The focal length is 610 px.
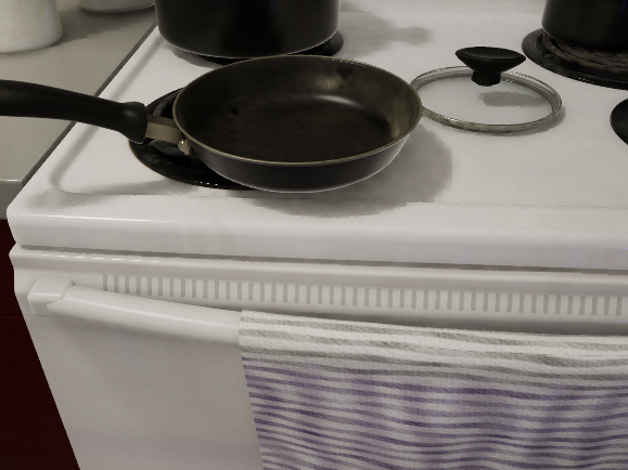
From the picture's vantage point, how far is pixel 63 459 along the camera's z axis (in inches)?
30.71

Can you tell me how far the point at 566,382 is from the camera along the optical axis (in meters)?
0.406

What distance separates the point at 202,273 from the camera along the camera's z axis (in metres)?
0.444

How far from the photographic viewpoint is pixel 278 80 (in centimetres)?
56.2

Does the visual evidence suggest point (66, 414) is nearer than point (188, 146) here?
No

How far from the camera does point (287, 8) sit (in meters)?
0.642

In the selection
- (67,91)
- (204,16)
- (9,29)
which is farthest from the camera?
(9,29)

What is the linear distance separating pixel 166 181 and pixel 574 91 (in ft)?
1.412

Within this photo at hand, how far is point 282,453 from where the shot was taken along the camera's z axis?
1.603ft

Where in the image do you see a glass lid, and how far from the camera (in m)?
[504,104], 0.563 m

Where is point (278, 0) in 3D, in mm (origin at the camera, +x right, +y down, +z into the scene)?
(-38, -246, 633)

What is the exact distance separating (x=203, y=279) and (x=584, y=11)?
526 mm

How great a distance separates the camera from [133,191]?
47.3 cm

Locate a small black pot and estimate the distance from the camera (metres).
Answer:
(578, 4), 0.678 metres

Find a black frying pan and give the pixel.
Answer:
(261, 143)

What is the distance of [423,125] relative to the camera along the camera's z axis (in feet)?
1.872

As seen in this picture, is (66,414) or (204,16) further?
(204,16)

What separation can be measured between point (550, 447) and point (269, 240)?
0.819ft

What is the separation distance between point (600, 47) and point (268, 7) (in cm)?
37.5

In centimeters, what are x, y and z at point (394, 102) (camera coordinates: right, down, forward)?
(6.8, -11.3, 51.9)
